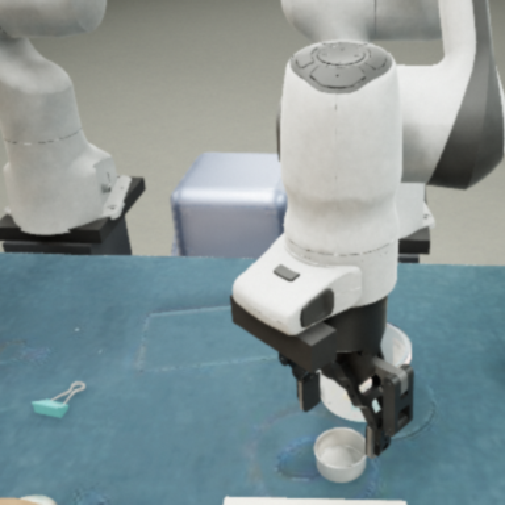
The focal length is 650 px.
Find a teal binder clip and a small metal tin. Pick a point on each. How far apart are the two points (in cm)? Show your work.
Teal binder clip: pixel (58, 410), depth ≈ 67.3 cm
Small metal tin: pixel (347, 455), depth ≈ 62.9 cm
Offset across the image ≈ 29.9 cm
Depth offset = 67.3 − 62.9 = 4.4 cm
Straight-line distance = √(offset across the image² + depth offset²) = √(29.9² + 4.4²) = 30.2 cm
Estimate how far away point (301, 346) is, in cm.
45.7
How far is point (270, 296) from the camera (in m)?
0.458
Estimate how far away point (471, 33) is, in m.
0.501
